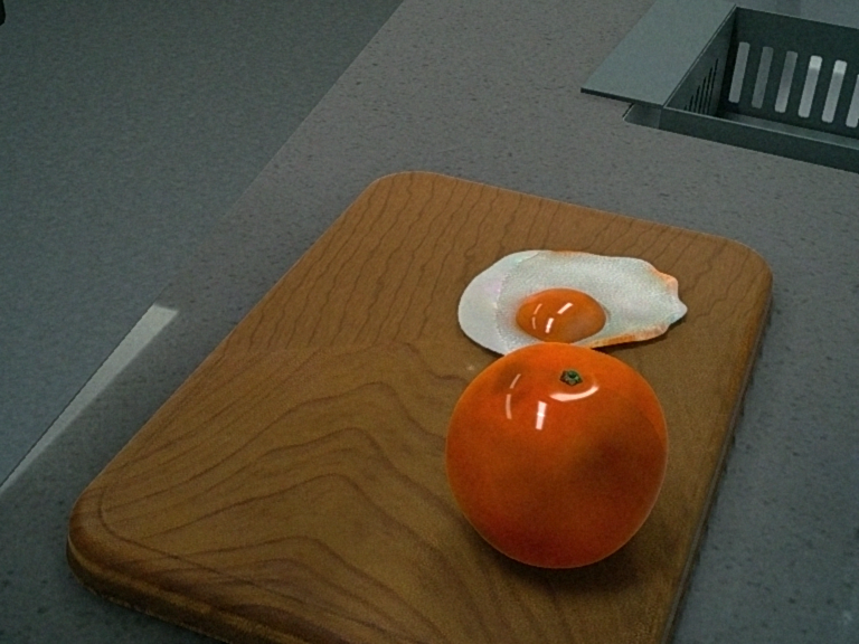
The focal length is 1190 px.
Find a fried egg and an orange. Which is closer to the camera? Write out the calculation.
Fried egg: pixel (553, 286), depth: about 54.8 cm
Orange: pixel (596, 424), depth: about 37.3 cm
Comparison: 37.3 < 54.8
Answer: orange
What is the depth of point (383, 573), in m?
0.41
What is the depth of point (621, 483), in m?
0.38
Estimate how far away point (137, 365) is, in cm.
52.5
